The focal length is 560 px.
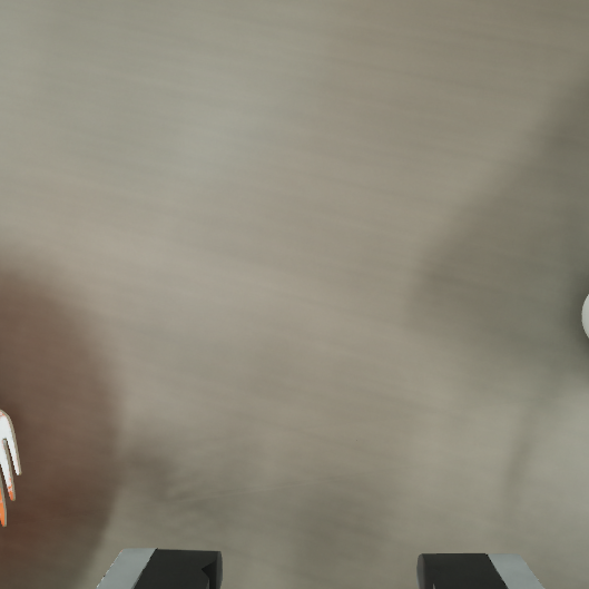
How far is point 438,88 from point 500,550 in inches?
6.74

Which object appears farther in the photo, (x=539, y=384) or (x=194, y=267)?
(x=194, y=267)

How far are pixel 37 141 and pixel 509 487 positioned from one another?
22.9 cm

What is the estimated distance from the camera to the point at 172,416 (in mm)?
211

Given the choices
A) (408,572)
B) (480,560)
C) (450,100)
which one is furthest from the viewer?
(450,100)

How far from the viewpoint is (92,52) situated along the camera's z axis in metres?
0.242

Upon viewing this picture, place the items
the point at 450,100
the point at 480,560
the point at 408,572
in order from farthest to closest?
1. the point at 450,100
2. the point at 408,572
3. the point at 480,560

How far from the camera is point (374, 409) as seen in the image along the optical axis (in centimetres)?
20.2

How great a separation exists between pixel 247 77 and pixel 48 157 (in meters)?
0.089

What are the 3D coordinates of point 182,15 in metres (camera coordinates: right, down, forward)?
(-0.047, -0.116, 0.239)

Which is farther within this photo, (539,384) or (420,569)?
(539,384)

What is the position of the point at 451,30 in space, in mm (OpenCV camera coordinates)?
(61, -102, 223)

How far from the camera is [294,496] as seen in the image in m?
0.201

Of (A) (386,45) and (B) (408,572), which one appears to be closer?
(B) (408,572)

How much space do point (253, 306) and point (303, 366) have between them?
0.030 meters

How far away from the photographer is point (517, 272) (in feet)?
0.669

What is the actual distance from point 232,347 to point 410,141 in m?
0.104

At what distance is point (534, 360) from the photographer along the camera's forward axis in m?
0.198

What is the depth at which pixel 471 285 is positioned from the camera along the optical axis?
0.673ft

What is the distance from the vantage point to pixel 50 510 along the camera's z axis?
8.32 inches

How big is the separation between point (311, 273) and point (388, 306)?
0.032m

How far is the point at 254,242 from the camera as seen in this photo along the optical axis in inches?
8.61

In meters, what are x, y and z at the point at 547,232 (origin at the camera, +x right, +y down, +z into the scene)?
(0.092, -0.023, 0.205)
